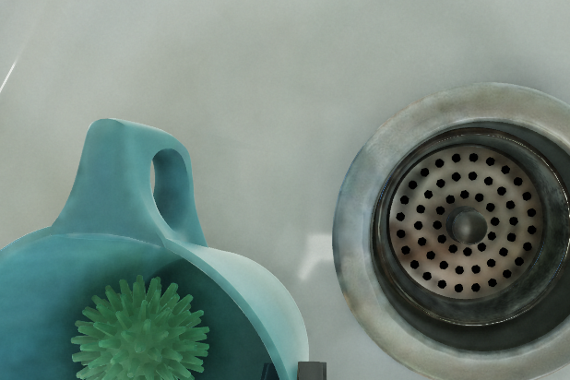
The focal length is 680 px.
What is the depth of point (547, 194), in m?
0.291
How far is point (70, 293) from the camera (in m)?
0.195
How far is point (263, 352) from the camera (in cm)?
21.3
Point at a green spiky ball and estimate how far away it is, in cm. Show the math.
Location: (155, 345)
Edge pixels: (74, 343), (205, 343)
Size in the image = 205 − 74 = 131 px
Actual size ≈ 3.8 cm
Distance from the camera = focal length × actual size / size in the image = 680 × 3.8 / 131 = 19.7 cm
